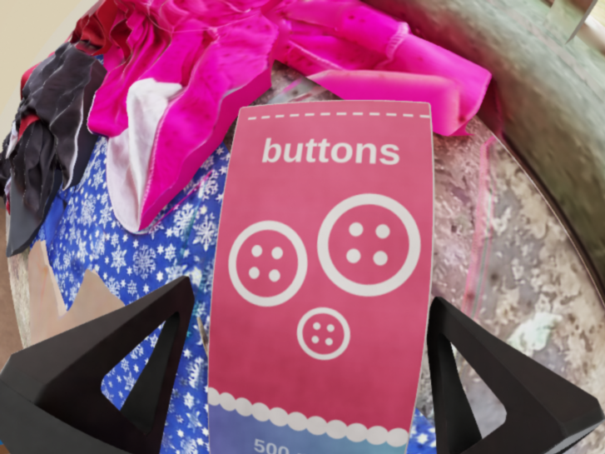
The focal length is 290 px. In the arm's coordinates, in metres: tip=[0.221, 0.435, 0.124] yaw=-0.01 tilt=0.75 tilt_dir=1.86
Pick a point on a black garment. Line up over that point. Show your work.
Black garment: pixel (39, 159)
Spot straight below the gripper: (335, 294)
Gap right in the picture ≈ -0.370 m
Gap up in the picture ≈ 0.110 m
Picture right, in the arm's axes = (cos(yaw), sin(yaw)) = (cos(-0.01), sin(-0.01)) = (1.000, -0.010)
Picture up, in the arm's axes = (-sin(yaw), cos(yaw)) = (0.010, 1.000)
Move = gap right × picture right + gap up × picture up = -0.370 × (1.000, -0.010) + 0.110 × (0.010, 1.000) = (-0.369, 0.114) m
New position = tip + move = (0.221, 0.435) + (-0.369, 0.114) = (-0.148, 0.549) m
Distance to move = √((-0.369)² + 0.114²) = 0.386 m
Lined up before the move (within 0.02 m)? 0.386 ≥ 0.02, so no
